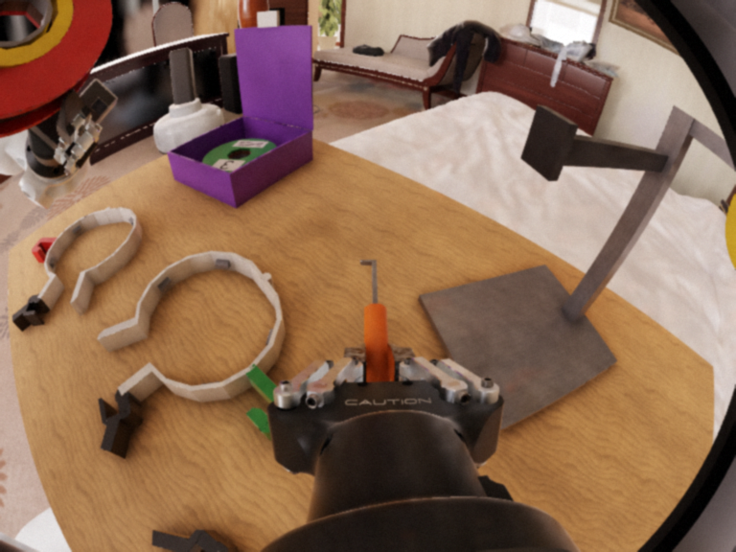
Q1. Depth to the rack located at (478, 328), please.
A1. About 29.4 centimeters

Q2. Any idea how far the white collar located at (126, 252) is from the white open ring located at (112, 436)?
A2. About 23.9 centimeters

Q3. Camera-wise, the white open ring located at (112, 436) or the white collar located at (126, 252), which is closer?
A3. The white open ring

